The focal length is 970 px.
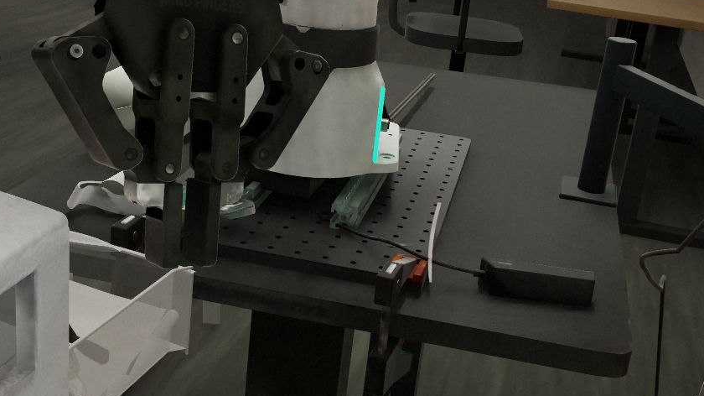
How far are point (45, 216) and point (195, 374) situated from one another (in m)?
1.855

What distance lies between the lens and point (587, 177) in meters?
1.115

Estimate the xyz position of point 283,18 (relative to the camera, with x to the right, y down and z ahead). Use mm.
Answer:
(-63, -166, 896)

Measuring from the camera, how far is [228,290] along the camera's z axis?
82.5cm

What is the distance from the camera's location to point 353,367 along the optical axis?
2.238 metres

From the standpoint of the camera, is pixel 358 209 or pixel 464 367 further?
pixel 464 367

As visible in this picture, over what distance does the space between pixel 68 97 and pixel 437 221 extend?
616mm

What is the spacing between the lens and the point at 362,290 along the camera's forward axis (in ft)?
2.731

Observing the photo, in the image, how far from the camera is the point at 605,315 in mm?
836

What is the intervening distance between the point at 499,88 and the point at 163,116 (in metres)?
1.238

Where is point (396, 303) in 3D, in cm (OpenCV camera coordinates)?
(3.8, 8.9, 81.6)

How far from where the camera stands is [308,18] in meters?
0.886

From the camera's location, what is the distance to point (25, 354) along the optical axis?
33.7 cm

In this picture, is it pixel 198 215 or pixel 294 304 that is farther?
pixel 294 304

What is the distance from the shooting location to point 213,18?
0.412 meters

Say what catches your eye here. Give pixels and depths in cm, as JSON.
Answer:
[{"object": "black hub", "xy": [499, 277], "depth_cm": 83.9}]

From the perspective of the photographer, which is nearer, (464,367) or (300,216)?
(300,216)

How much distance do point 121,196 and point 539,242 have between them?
41.2cm
